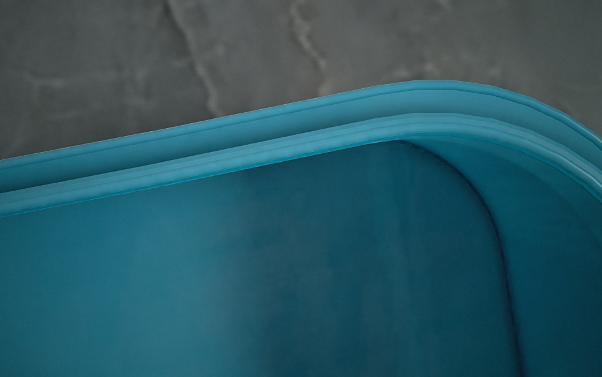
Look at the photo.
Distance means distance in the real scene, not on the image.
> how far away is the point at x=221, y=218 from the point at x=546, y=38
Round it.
Looks like 6 centimeters.
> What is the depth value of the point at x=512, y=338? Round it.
Its depth is about 11 centimeters.
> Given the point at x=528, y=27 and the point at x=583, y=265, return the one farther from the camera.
That's the point at x=528, y=27.
